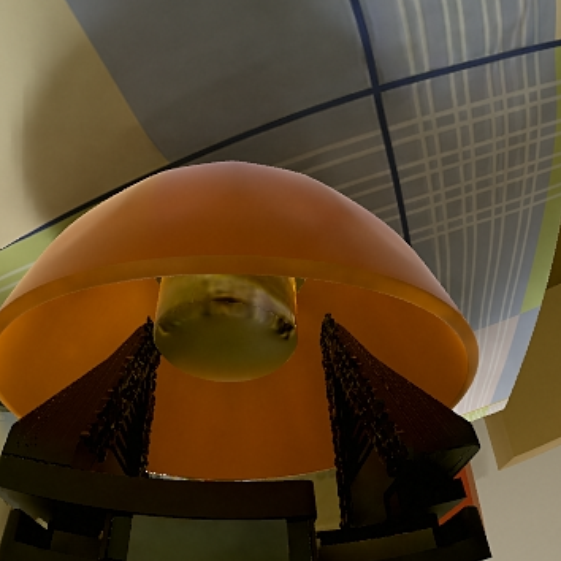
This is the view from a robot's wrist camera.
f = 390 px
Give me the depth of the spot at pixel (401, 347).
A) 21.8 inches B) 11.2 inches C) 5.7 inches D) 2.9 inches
C
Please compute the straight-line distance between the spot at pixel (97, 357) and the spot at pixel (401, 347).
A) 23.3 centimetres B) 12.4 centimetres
B
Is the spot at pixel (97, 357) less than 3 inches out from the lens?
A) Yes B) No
B
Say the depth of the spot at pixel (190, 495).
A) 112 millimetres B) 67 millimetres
B
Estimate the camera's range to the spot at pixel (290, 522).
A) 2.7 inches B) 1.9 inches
A
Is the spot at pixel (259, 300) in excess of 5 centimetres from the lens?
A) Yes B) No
A
